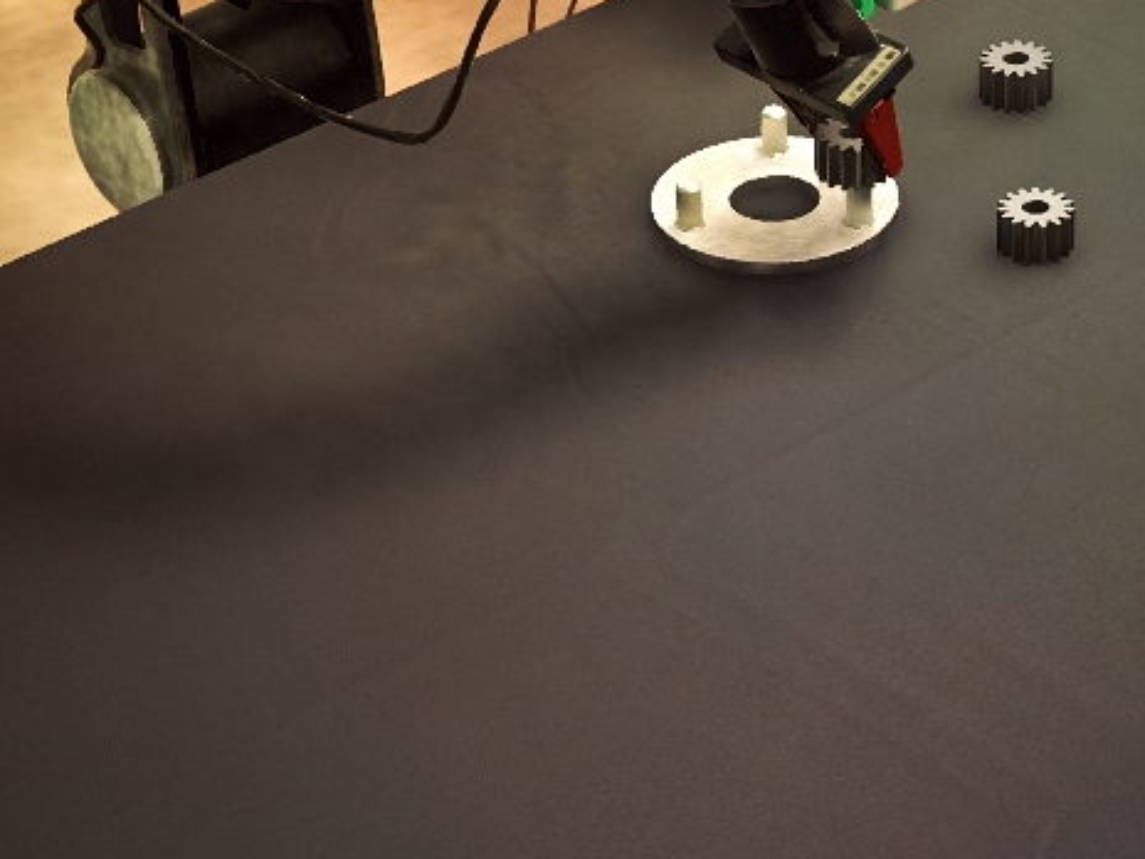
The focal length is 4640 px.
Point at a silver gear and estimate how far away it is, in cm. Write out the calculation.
Pixel: (857, 171)
Edges: (819, 123), (860, 192)
Size in pixels = sqrt((860 - 819)^2 + (192 - 123)^2) = 80 px
Real size: about 4.5 cm
Distance = focal length * real size / size in pixels = 4640 * 4.5 / 80 = 261.0 cm
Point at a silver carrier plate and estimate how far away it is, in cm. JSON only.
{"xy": [726, 235], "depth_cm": 254.0}
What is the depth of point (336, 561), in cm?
230.1
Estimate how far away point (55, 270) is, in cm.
254.1
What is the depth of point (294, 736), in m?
2.181
